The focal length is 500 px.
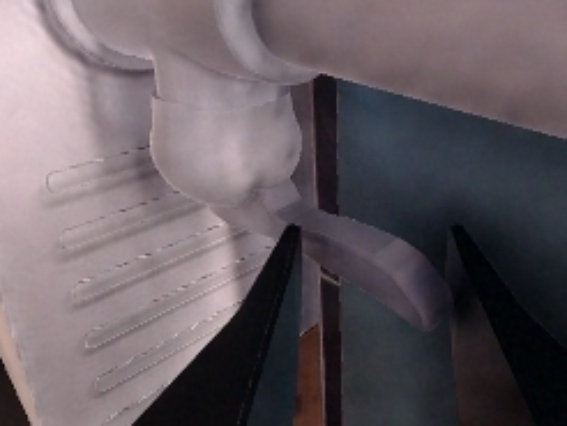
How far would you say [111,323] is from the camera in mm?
181

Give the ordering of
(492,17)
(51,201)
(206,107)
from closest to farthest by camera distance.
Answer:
(492,17)
(206,107)
(51,201)

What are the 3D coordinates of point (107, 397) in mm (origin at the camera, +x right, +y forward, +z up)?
(-58, 192, -61)

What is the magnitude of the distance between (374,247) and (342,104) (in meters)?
0.05

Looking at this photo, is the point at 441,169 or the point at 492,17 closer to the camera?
the point at 492,17

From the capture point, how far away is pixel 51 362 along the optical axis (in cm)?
17.4

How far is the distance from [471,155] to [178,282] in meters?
0.12

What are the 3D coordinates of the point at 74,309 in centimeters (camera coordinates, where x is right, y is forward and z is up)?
(-6.3, 17.2, -2.8)

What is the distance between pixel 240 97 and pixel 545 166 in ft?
0.21

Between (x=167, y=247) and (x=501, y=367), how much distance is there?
131 mm

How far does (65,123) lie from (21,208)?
0.03 metres

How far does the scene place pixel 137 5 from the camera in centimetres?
10.4

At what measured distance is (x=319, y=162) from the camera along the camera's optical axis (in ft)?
0.68

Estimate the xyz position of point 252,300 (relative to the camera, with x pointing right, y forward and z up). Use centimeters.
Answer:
(-0.4, 8.6, -1.4)

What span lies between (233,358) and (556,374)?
0.04 metres

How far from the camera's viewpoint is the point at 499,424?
76mm

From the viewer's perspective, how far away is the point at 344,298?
0.575ft

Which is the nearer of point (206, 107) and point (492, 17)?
point (492, 17)

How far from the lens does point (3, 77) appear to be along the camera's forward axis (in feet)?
0.44

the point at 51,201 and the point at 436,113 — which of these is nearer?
the point at 436,113

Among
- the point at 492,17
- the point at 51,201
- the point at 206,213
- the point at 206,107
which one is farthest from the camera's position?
the point at 206,213

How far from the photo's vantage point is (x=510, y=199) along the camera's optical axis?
0.10m

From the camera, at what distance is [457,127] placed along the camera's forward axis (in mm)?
108
